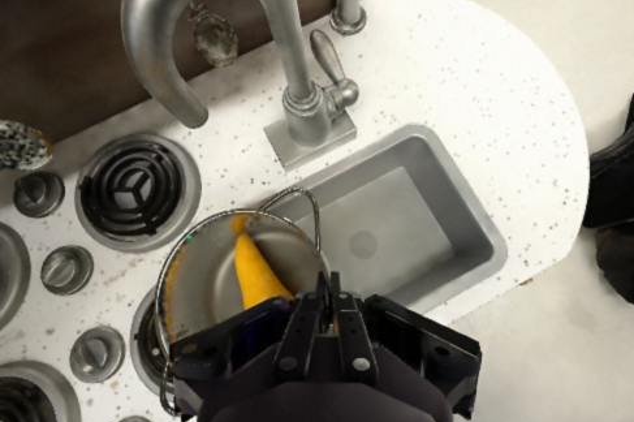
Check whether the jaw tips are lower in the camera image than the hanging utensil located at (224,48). Yes.
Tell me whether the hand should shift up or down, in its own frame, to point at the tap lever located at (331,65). Move the gripper up.
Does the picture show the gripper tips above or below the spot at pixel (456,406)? The gripper tips appear above the spot at pixel (456,406) in the picture.
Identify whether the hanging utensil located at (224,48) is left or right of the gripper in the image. Confirmed: left.
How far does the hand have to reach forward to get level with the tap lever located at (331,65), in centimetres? 9.6 centimetres from the fingertips.
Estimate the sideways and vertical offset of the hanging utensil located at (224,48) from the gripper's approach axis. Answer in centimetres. The gripper should go 9.7 centimetres left and 19.4 centimetres up.
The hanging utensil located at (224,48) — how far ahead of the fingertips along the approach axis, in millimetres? About 88 millimetres along the axis.
